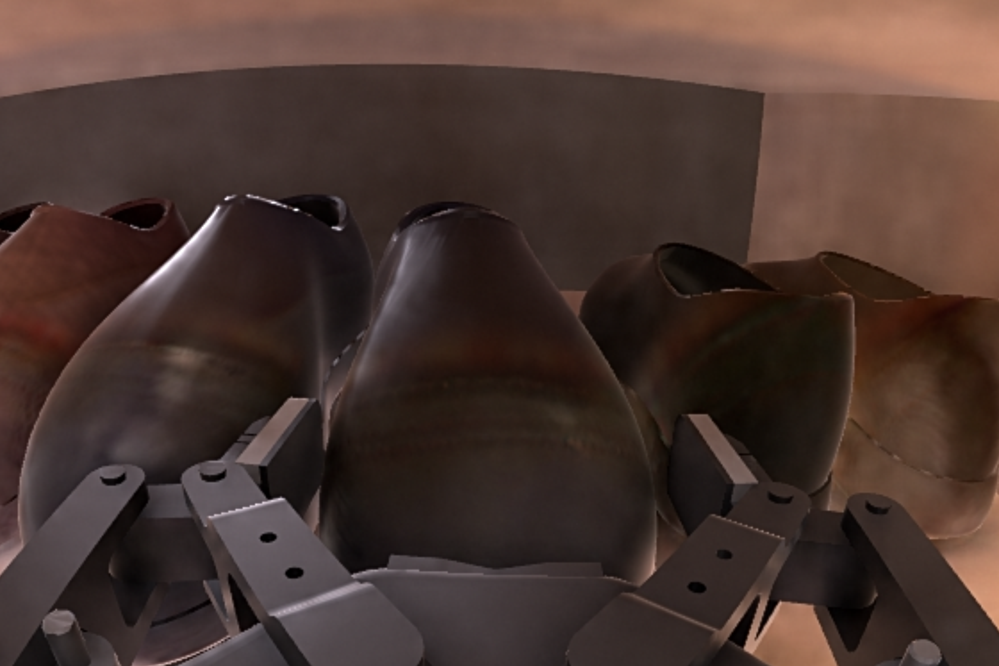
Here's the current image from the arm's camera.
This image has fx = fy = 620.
Aligning with the point at x=334, y=272. Lateral correction? Vertical correction? Roughly is fine.
=> Aiming the tool tip at the point at x=334, y=272 without moving forward requires 7 centimeters left and 2 centimeters up.
sideways move needed to align with the point at x=338, y=252? Roughly is fine.
=> Relative to the jaws, the side-to-side position of the point at x=338, y=252 is 7 centimeters left.
How far forward along the gripper's pointing direction does the point at x=338, y=252 sit relative to the gripper's fingertips? Roughly is fine.
=> Moving straight along its axis, the tool tip reaches the level of the point at x=338, y=252 after 11 centimeters.
Across and up/down, how far is the point at x=82, y=258 from where the TCP is pointing? Roughly is fine.
=> For the TCP to aim directly at the point at x=82, y=258, the required in-plane correction is 16 centimeters left and 4 centimeters up.
